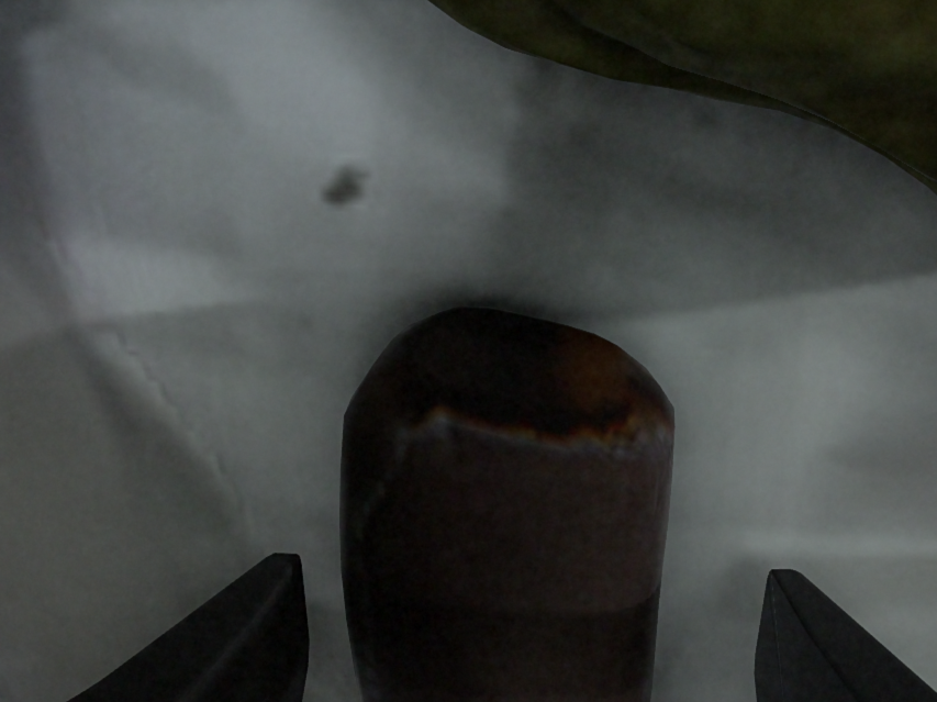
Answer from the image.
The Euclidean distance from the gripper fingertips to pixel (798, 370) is 3.7 centimetres.
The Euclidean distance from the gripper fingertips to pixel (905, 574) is 4.1 centimetres.
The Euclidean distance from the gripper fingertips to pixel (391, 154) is 4.9 centimetres.
